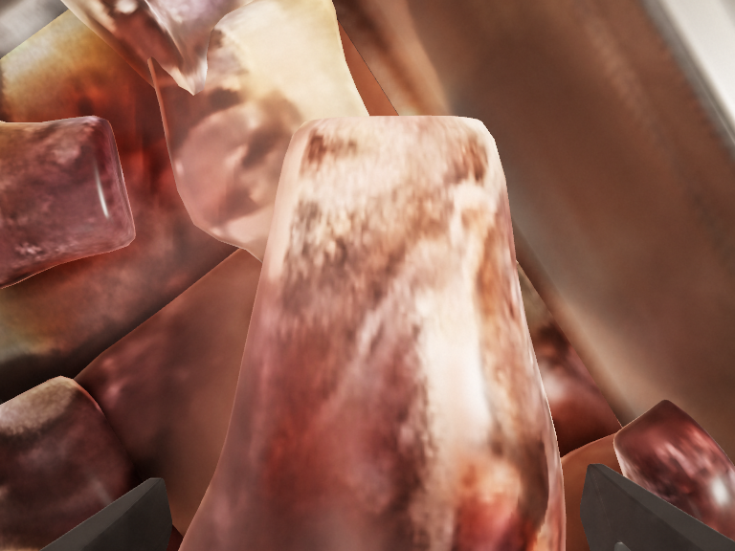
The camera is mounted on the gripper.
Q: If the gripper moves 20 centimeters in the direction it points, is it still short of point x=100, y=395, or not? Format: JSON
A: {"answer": false}
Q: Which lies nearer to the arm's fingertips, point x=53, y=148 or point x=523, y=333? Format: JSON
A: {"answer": "point x=523, y=333"}
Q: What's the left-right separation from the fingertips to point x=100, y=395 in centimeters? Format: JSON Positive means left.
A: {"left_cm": 11.7}
